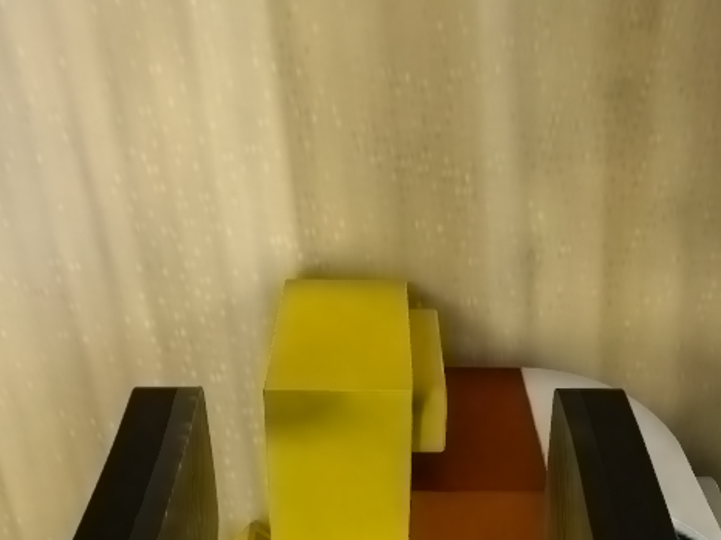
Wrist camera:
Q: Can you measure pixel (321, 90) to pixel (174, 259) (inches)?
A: approx. 1.4 inches
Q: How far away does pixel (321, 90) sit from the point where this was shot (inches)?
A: approx. 5.4 inches
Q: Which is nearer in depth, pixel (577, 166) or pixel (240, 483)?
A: pixel (577, 166)
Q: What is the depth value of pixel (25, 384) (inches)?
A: approx. 6.3 inches
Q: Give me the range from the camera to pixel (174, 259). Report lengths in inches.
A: approx. 5.9 inches
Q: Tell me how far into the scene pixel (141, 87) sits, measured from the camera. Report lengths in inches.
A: approx. 5.4 inches
